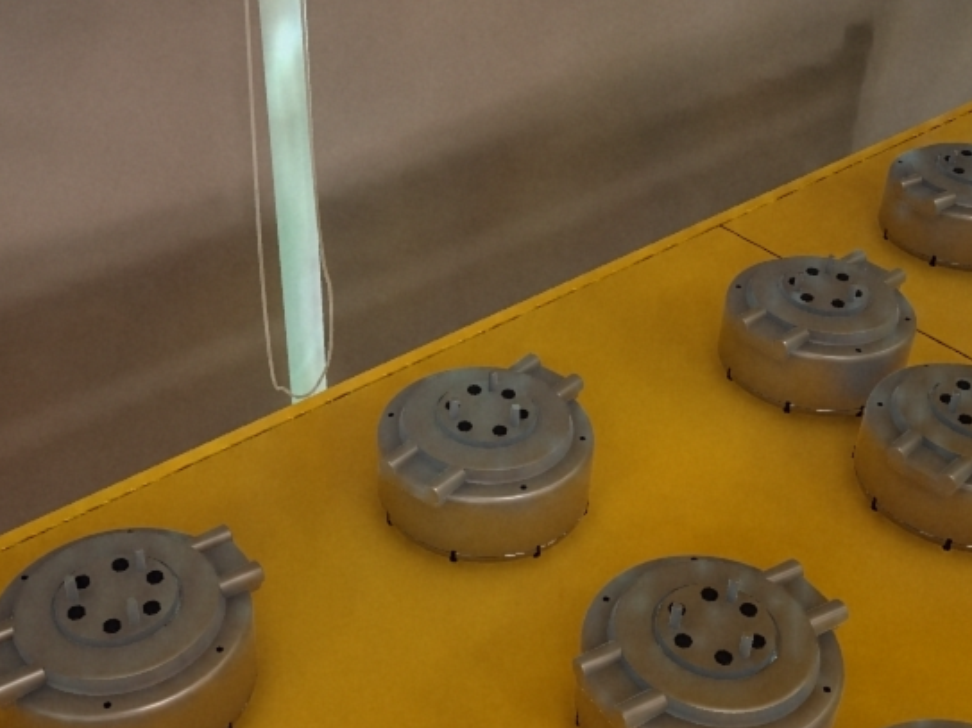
Prompt: Ignore everything else; how wide is the motor at <500, 494>? Tell me briefly.
Response: 0.094 m

Prompt: How far is the motor at <500, 494> from where the picture was taken? Tell me briefly.
Response: I'd say 0.531 m.

